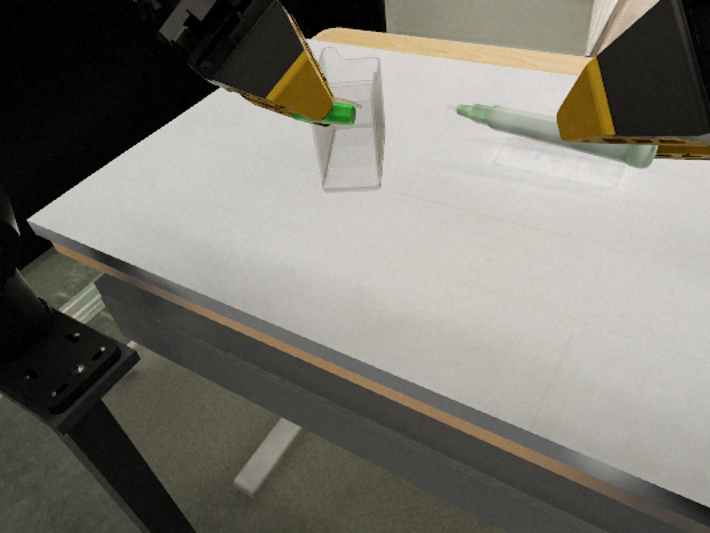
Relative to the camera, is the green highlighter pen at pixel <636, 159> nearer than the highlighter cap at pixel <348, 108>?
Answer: Yes.
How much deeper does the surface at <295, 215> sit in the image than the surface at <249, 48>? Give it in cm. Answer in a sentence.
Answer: Subtracting the depth of the surface at <249, 48> from that of the surface at <295, 215> gives 23.9 cm.
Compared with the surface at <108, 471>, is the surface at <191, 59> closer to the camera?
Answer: Yes.
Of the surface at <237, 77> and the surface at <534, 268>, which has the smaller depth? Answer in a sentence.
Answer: From the camera's viewpoint, the closer of the surface at <237, 77> and the surface at <534, 268> is the surface at <237, 77>.
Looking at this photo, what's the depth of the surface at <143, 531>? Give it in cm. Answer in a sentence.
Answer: The camera depth at the surface at <143, 531> is 72.5 cm.
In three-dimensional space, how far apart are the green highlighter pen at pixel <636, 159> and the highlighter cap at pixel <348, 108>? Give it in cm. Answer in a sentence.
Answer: The Euclidean distance from the green highlighter pen at pixel <636, 159> to the highlighter cap at pixel <348, 108> measures 17.1 cm.
